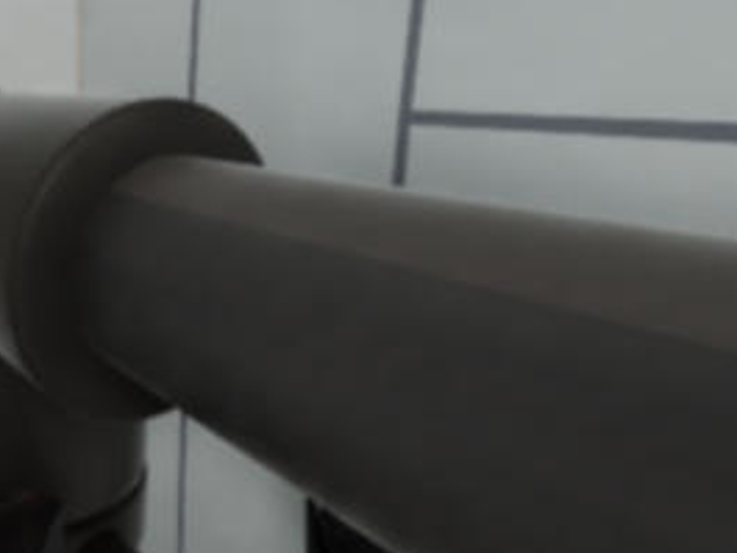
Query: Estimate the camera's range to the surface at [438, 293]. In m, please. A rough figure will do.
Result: 0.03 m
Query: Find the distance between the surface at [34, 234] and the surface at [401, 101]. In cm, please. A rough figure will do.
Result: 4 cm
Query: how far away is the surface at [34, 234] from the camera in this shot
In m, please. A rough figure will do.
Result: 0.04 m
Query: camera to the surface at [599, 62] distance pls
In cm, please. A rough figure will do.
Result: 6 cm
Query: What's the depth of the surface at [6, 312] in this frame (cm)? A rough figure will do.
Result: 4 cm
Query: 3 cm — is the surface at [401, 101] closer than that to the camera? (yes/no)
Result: No
